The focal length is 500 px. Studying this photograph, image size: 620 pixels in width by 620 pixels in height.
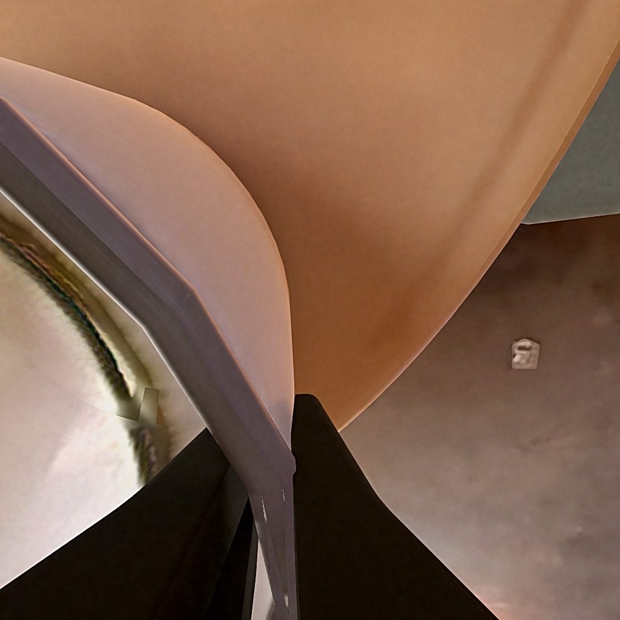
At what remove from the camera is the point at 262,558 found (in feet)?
0.265

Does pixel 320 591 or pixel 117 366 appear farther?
pixel 117 366

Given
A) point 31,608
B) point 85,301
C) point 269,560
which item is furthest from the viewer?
point 85,301

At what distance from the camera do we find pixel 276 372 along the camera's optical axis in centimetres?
7.0

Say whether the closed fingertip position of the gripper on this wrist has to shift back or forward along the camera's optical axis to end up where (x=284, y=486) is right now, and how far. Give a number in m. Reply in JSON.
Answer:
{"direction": "back", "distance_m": 0.033}

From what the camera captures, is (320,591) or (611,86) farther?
(611,86)

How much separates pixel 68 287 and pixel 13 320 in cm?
2.1

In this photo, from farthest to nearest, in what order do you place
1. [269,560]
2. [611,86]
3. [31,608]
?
1. [611,86]
2. [269,560]
3. [31,608]

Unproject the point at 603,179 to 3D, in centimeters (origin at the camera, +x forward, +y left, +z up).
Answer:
(38.2, -22.3, 9.9)

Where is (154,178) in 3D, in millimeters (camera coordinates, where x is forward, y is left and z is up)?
(62, 19, 16)

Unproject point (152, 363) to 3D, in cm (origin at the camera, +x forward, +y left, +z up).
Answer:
(14.6, 4.5, -1.6)

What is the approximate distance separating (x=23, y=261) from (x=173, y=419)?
61 millimetres

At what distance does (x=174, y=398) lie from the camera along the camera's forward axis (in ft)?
0.486

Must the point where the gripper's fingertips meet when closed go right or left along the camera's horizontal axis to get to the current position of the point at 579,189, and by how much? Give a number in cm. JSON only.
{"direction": "right", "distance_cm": 21.3}

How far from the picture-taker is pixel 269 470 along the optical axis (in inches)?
1.85

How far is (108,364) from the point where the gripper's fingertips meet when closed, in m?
0.089

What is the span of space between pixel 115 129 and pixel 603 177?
408 mm

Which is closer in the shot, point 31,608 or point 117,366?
point 31,608

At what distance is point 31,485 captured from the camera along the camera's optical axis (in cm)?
13.2

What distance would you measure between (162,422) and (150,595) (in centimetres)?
12.2

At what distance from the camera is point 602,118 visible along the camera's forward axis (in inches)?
14.32

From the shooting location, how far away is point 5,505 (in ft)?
0.419

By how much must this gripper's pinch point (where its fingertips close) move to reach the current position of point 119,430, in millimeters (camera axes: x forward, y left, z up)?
(66, 51, -17)

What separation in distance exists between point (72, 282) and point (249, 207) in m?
0.067

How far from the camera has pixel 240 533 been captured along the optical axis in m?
0.067

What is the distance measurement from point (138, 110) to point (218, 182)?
0.019m

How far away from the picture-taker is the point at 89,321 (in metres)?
0.144
